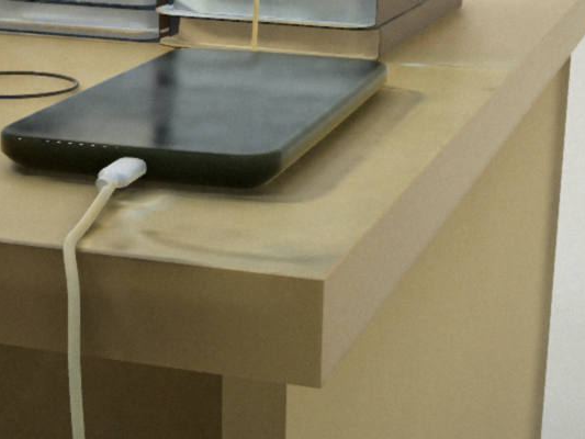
Okay, the spot at pixel column 454, row 270 versus the black phone at column 265, row 131: which one's closer to the camera? Answer: black phone at column 265, row 131
Okay, the spot at pixel column 436, row 435 versus the spot at pixel column 313, row 87: which one's closer to the camera? Answer: spot at pixel column 313, row 87
Okay, the spot at pixel column 457, row 267 versus the spot at pixel column 133, row 77: which one's closer to the camera? Answer: spot at pixel column 133, row 77
